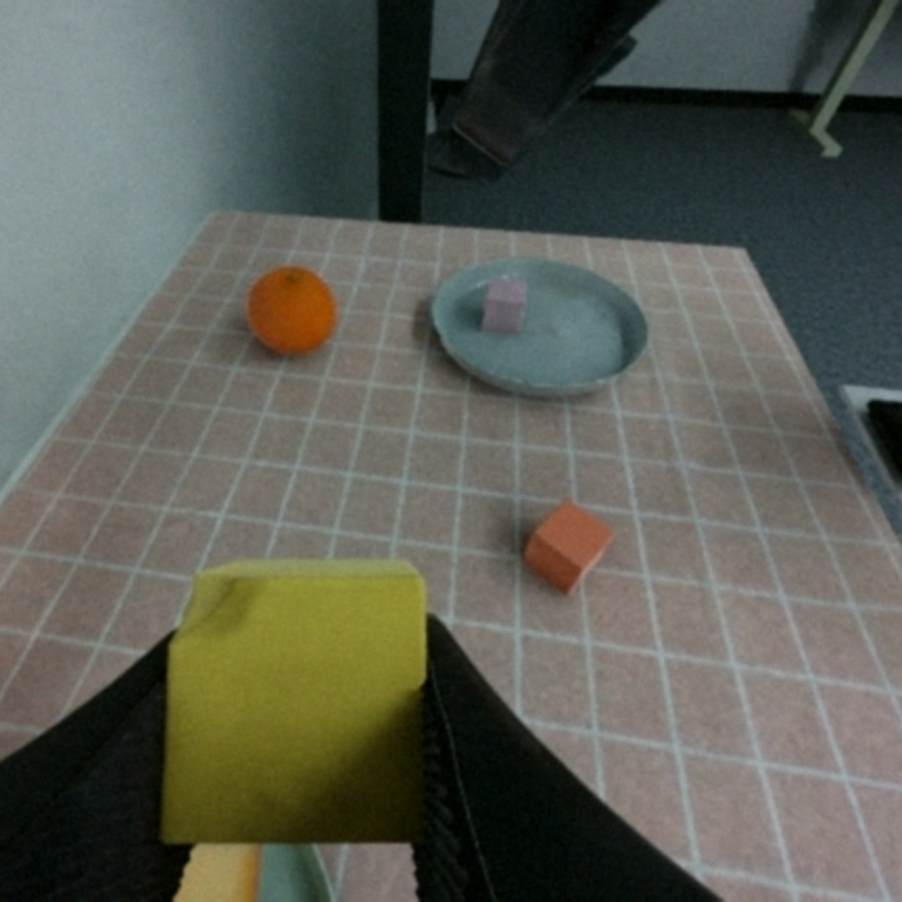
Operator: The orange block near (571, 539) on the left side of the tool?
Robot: no
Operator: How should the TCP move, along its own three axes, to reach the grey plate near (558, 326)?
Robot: 172 mm to the right; 32 mm up; 400 mm forward
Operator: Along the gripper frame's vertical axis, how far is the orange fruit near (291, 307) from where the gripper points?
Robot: 50 mm up
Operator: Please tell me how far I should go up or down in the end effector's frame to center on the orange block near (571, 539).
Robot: 72 mm down
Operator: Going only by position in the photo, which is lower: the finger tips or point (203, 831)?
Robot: point (203, 831)
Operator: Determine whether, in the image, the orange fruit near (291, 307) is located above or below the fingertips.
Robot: above
